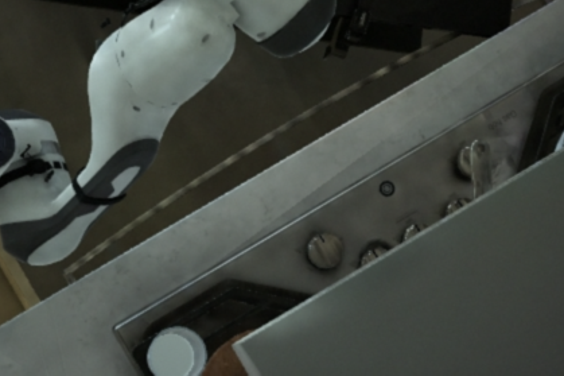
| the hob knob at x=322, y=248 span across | 5 cm |
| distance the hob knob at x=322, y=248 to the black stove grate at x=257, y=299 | 10 cm |
